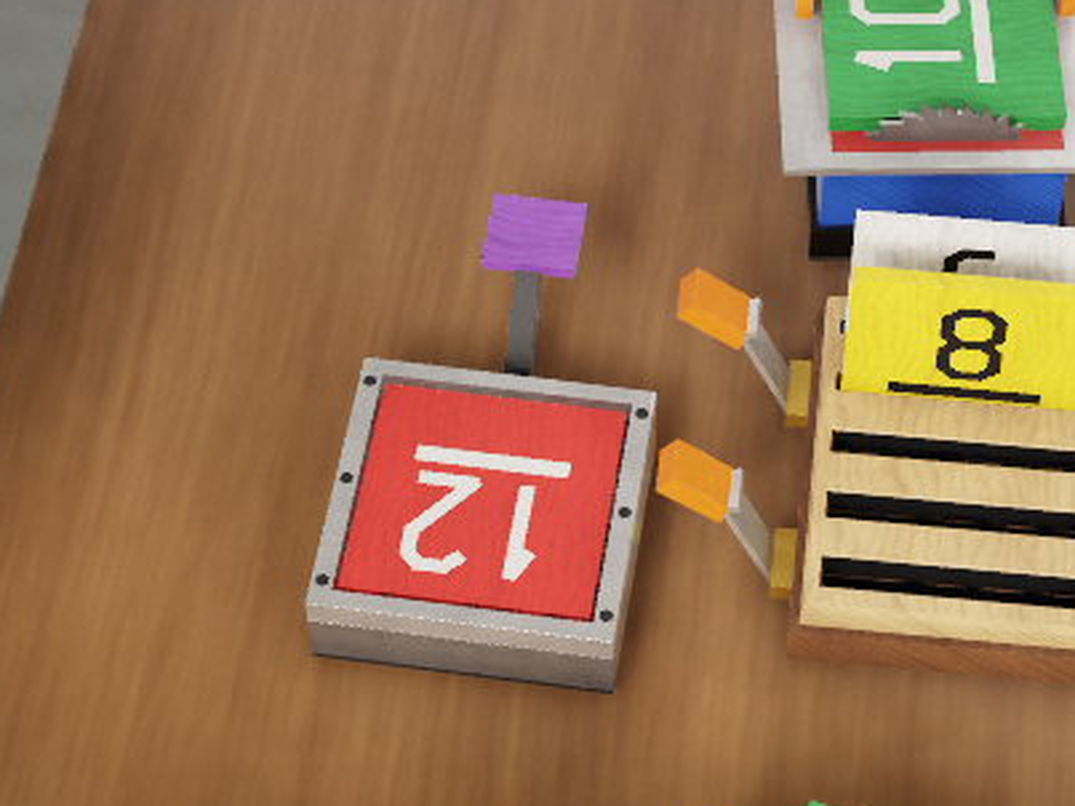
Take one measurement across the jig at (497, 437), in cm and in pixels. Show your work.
Physical size ≈ 14.0 cm
Endpoints: (352, 413), (653, 464)
Size in the image = sqrt((653 - 352)^2 + (464 - 413)^2) = 305 px
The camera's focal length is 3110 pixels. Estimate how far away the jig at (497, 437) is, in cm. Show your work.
Depth = focal length * physical size / size in the image = 3110 * 14.0 / 305 = 142.8 cm
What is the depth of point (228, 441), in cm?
146.0
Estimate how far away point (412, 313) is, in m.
1.503
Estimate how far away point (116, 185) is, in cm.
154.9
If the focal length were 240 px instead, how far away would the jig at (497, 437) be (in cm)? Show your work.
Depth = focal length * physical size / size in the image = 240 * 14.0 / 305 = 11.0 cm
